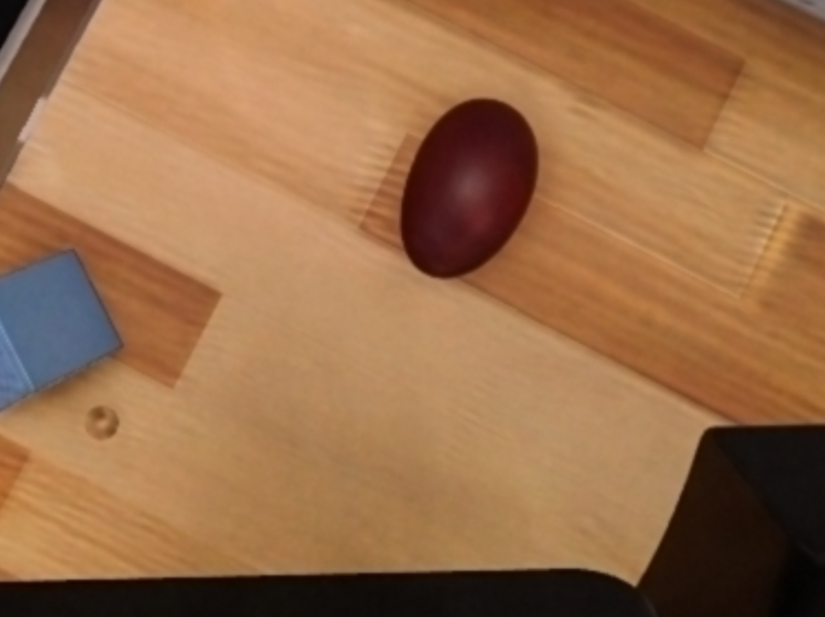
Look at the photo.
The longest side of the dark red egg seen at (453,175) is approximately 4.9 centimeters.
For the dark red egg seen at (453,175), the width is 3.2 centimeters.
Along the camera's viewing axis, the dark red egg seen at (453,175) is 21.6 centimeters out.
